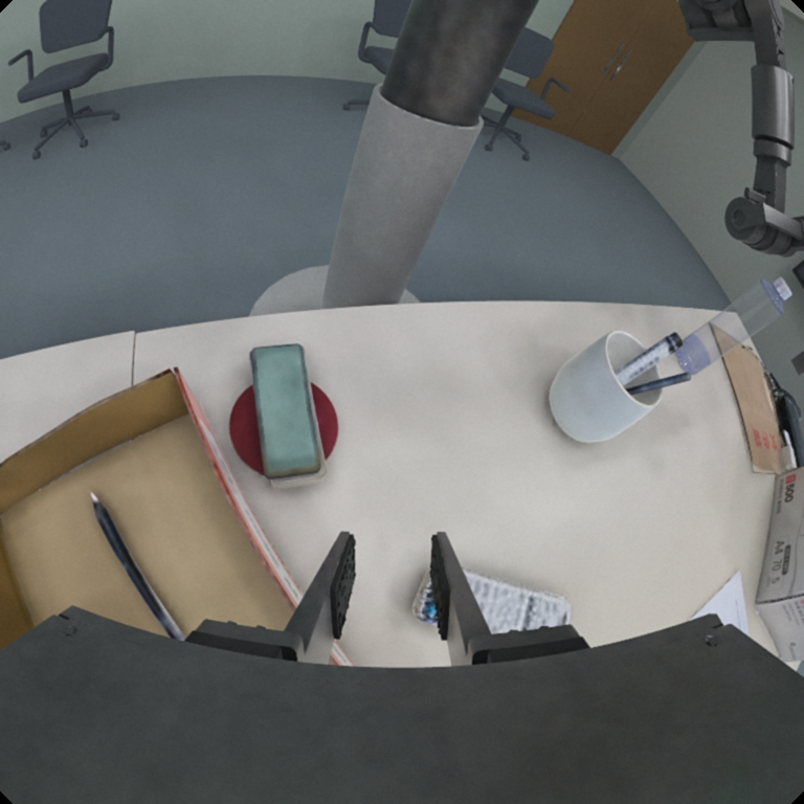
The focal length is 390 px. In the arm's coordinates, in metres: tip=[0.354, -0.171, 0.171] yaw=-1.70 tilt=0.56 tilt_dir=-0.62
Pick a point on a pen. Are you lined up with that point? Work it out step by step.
Pen: at (656, 355)
Going straight down, the gripper lands at: (349, 563)
Offset right in the picture ≈ 0.265 m
Offset up in the picture ≈ 0.171 m
Picture right, in the arm's axes = (cos(yaw), sin(yaw)) = (cos(-1.70), sin(-1.70)) = (-0.129, -0.992)
Picture up, in the arm's axes = (-sin(yaw), cos(yaw)) = (0.992, -0.129)
Move = offset right * picture right + offset up * picture up = 0.265 * (-0.129, -0.992) + 0.171 * (0.992, -0.129) = (0.135, -0.285) m
Target = tip + move = (0.354, -0.171) + (0.135, -0.285) = (0.489, -0.456) m
Distance to move = sqrt(0.135^2 + (-0.285)^2) = 0.315 m
Lined up (within 0.02 m)? 0.315 >= 0.02, so no
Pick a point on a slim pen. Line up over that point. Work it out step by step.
Slim pen: at (165, 623)
Going straight down, the gripper lands at: (349, 563)
Offset right in the picture ≈ -0.133 m
Offset up in the picture ≈ -0.060 m
Picture right, in the arm's axes = (cos(yaw), sin(yaw)) = (cos(-1.70), sin(-1.70)) = (-0.129, -0.992)
Picture up, in the arm's axes = (-sin(yaw), cos(yaw)) = (0.992, -0.129)
Move = offset right * picture right + offset up * picture up = -0.133 * (-0.129, -0.992) + (-0.060) * (0.992, -0.129) = (-0.042, 0.140) m
Target = tip + move = (0.354, -0.171) + (-0.042, 0.140) = (0.312, -0.031) m
Distance to move = sqrt((-0.042)^2 + 0.140^2) = 0.146 m
Already lined up (within 0.02 m)? 0.146 >= 0.02, so no
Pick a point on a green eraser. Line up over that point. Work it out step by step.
Green eraser: at (290, 405)
Going straight down, the gripper lands at: (349, 563)
Offset right in the picture ≈ -0.056 m
Offset up in the picture ≈ 0.110 m
Picture right, in the arm's axes = (cos(yaw), sin(yaw)) = (cos(-1.70), sin(-1.70)) = (-0.129, -0.992)
Picture up, in the arm's axes = (-sin(yaw), cos(yaw)) = (0.992, -0.129)
Move = offset right * picture right + offset up * picture up = -0.056 * (-0.129, -0.992) + 0.110 * (0.992, -0.129) = (0.116, 0.041) m
Target = tip + move = (0.354, -0.171) + (0.116, 0.041) = (0.470, -0.130) m
Distance to move = sqrt(0.116^2 + 0.041^2) = 0.123 m
Already lined up (within 0.02 m)? 0.123 >= 0.02, so no
